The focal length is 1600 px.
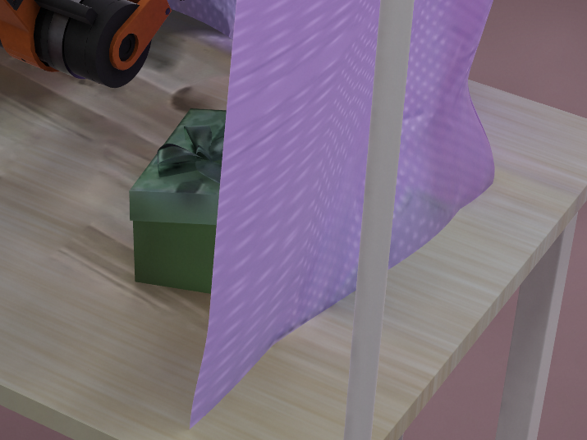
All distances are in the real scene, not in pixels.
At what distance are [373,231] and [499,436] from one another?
936mm

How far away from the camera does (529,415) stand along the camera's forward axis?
1.867m

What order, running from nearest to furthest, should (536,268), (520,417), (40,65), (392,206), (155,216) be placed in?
(392,206) → (40,65) → (155,216) → (536,268) → (520,417)

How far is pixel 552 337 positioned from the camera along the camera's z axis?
1.824m

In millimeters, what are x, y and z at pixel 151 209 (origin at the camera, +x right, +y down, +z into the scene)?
(-123, -9, 1389)

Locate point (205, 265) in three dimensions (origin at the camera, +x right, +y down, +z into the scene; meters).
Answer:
(-0.078, 0.040, 1.417)

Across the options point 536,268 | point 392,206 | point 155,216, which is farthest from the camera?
point 536,268

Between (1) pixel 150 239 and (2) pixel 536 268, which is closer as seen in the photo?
(1) pixel 150 239

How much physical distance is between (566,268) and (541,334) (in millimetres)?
83

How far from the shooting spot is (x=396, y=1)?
93.0 cm

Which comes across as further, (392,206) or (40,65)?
(40,65)

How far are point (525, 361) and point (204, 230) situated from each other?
0.575 meters

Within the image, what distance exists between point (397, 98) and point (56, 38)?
0.810 ft

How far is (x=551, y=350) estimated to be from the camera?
184.1 cm

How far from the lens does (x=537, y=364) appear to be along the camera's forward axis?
1821 millimetres

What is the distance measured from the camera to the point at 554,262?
1.734m

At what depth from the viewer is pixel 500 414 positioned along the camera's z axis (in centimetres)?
188.9

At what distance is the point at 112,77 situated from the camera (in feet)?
3.544

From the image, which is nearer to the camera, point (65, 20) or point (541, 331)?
point (65, 20)

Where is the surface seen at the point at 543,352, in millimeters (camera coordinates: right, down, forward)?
(285, 151, 1813)

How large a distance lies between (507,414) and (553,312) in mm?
163

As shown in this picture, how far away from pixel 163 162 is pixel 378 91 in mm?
475

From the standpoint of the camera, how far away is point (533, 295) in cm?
177.2
